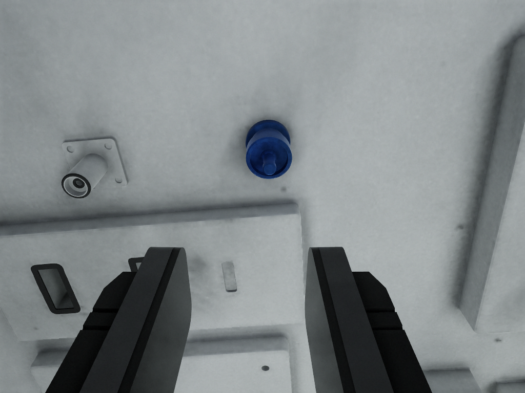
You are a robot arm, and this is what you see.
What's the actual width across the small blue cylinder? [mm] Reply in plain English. My estimate is 13 mm.
